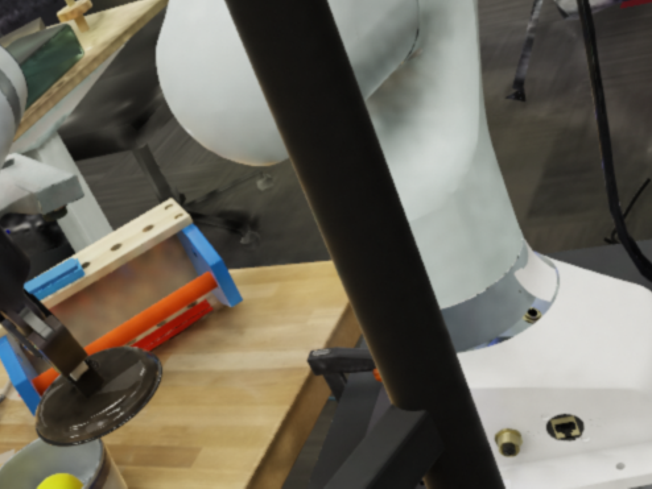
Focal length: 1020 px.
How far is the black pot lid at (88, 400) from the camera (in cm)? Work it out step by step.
Physical size ≈ 12.3 cm
Edges: (38, 435), (156, 356)
Apparent size = √((156 − 38)² + (435 − 356)²) = 142 px
Distance from the camera = focal length × physical size / apparent size = 1020 × 12.3 / 142 = 88.4 cm
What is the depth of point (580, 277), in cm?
67.4
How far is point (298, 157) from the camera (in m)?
0.310
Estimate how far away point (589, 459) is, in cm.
65.5
